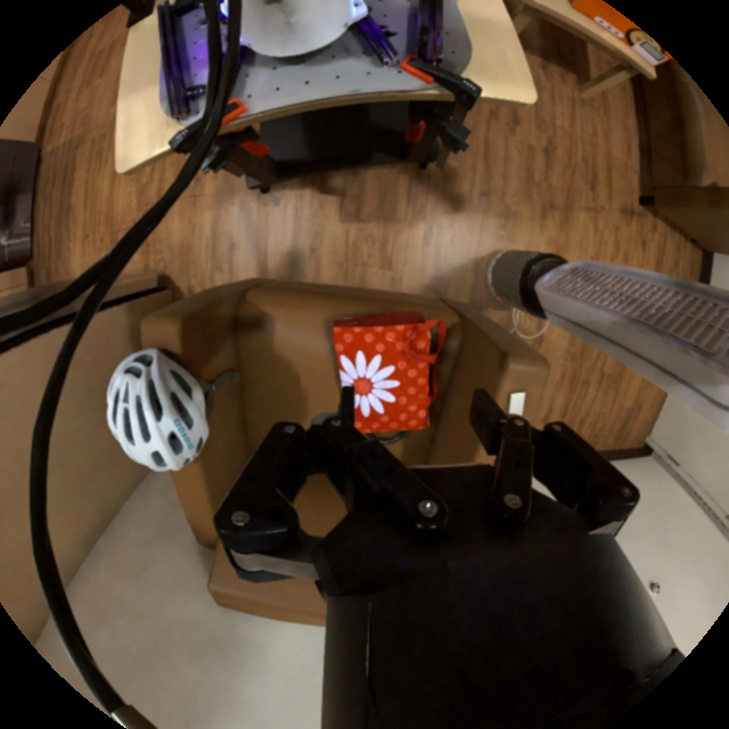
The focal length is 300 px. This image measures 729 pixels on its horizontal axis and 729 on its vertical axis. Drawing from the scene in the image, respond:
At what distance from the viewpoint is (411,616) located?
34 mm

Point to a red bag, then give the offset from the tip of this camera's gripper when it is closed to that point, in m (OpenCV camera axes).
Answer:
(368, 349), offset (-0.019, -0.052, 0.461)

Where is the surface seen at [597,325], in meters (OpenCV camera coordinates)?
(0.474, -0.080, 0.479)

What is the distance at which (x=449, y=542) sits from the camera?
65 millimetres

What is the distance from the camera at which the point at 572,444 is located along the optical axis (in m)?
0.10

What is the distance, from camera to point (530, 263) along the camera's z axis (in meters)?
0.77

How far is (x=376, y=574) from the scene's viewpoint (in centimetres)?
5.7

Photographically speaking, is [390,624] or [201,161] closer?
[390,624]

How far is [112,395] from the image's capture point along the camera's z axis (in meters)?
0.38

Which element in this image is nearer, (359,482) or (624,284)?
(359,482)

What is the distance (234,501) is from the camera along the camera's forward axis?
73mm

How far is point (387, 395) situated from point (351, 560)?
62.6 cm

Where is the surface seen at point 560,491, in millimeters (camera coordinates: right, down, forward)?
(85, 55, 102)

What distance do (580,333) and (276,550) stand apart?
0.74 m

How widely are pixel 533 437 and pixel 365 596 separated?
106 millimetres

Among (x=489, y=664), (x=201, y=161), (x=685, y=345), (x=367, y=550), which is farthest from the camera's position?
(x=685, y=345)

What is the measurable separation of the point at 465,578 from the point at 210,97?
0.16 meters

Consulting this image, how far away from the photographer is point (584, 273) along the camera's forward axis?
2.038 ft

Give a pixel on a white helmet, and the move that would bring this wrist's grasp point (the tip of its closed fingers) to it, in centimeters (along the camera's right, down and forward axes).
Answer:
[153,437], offset (-36.8, 9.9, 21.9)
